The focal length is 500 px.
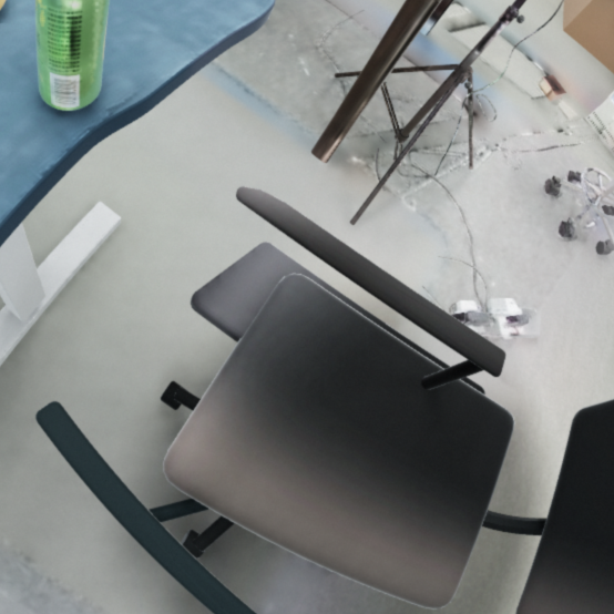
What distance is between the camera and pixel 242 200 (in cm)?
56.8

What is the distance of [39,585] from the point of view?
834mm

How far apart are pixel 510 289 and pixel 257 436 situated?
1.145 m

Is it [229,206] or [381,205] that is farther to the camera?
[381,205]

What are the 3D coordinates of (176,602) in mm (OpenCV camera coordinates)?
(-280, 629, 923)

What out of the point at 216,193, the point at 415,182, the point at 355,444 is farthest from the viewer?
the point at 415,182

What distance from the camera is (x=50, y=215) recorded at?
108.1 centimetres

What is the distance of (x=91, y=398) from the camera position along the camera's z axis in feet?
3.290

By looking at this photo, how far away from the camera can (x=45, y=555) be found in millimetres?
861

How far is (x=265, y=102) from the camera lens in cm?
141.4

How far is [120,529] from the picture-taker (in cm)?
93.7

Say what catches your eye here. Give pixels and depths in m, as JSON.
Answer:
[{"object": "green drink can", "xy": [63, 64], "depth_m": 0.322}]

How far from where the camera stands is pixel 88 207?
1.123 m

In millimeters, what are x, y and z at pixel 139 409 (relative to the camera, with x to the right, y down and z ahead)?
(-358, 228, 1034)

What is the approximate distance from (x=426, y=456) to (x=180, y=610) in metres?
0.643

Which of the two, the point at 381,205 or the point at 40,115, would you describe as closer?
the point at 40,115

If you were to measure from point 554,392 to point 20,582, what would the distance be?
1515 millimetres

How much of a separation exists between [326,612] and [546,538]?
63.2cm
